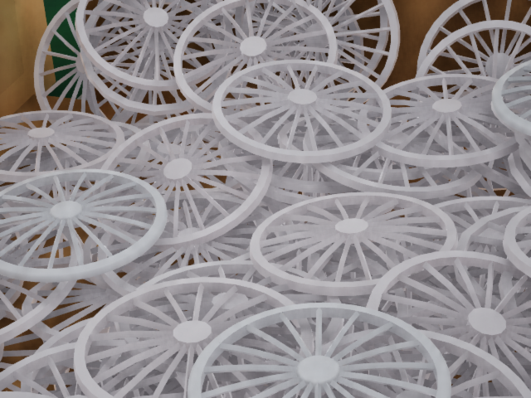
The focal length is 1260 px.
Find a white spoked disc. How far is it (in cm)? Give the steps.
Location: (321, 99)
Endpoints: (211, 111), (391, 111)
Size in pixels = 391 - 211 = 180 px
Actual size ≈ 5.1 cm
Distance = focal length · actual size / size in pixels = 1260 · 5.1 / 180 = 35.7 cm
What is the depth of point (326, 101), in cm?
36.2
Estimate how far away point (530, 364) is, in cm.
27.6
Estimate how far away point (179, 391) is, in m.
0.278
